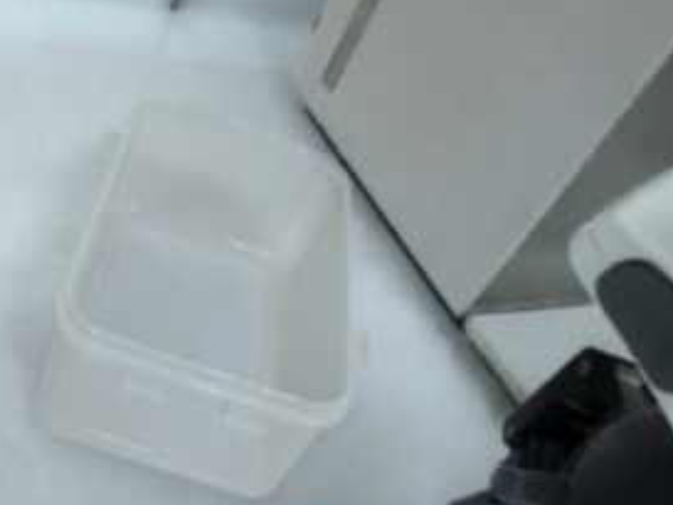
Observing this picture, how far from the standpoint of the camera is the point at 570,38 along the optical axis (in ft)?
1.381

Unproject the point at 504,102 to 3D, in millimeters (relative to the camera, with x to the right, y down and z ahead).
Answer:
(88, -83, 455)

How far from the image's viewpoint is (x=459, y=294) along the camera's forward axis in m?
0.487

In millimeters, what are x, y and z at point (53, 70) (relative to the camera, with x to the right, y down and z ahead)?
(-195, -125, 520)

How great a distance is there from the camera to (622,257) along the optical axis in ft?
0.621

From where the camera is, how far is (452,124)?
1.594ft

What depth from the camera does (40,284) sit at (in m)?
0.383

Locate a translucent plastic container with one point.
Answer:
[262, 348]

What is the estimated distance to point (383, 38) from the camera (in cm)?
53.2

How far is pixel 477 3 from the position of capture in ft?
1.535

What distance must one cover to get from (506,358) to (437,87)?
0.163 m

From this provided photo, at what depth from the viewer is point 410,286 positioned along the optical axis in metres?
0.519
